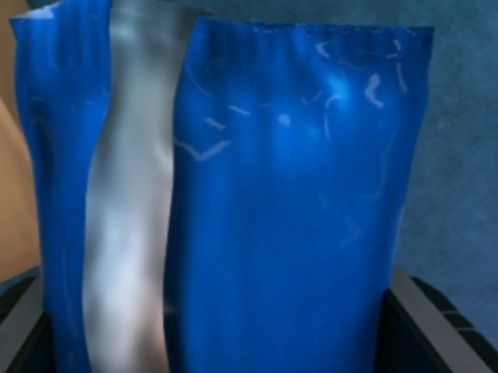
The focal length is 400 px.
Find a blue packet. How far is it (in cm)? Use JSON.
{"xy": [183, 273], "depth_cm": 5.8}
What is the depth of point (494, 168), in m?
0.18
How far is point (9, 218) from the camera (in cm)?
11.9
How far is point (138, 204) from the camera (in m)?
0.05
